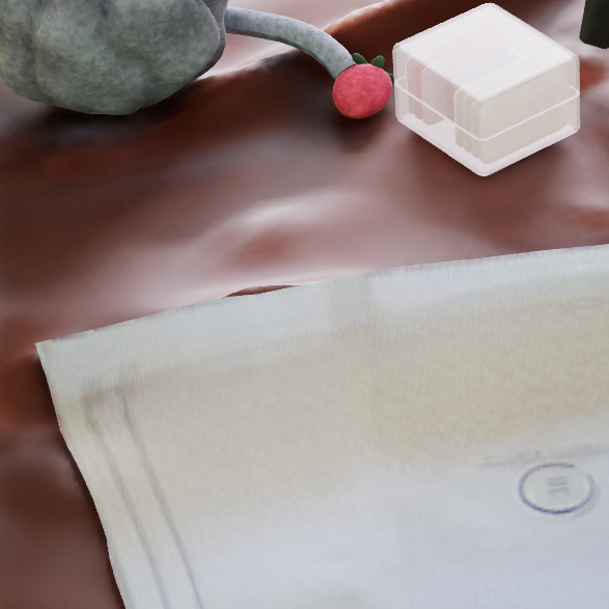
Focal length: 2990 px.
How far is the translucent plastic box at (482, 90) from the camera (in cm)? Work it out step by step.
True size: about 7.0 cm
Endpoints: (406, 125), (571, 51)
Size in pixels = sqrt((571 - 406)^2 + (125 - 51)^2) = 181 px
Distance = focal length * true size / size in pixels = 2990 * 7.0 / 181 = 115.6 cm
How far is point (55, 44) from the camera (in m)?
1.109
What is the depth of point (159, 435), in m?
0.990
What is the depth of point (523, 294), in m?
1.028
